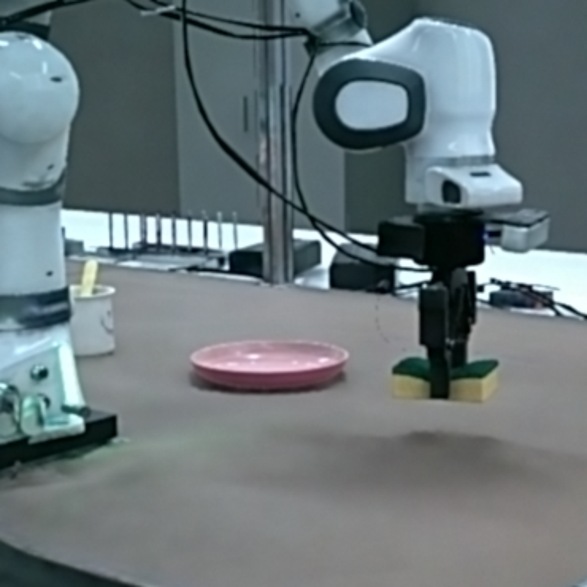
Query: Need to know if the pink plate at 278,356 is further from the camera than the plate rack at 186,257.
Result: no
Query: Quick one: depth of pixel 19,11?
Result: 133 centimetres
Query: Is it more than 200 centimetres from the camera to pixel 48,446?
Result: no
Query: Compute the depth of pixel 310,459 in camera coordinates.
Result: 133 centimetres
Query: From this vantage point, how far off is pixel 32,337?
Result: 134 centimetres
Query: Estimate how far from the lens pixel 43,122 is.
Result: 126 centimetres
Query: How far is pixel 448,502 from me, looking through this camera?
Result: 118 centimetres
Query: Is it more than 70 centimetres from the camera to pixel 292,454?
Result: yes
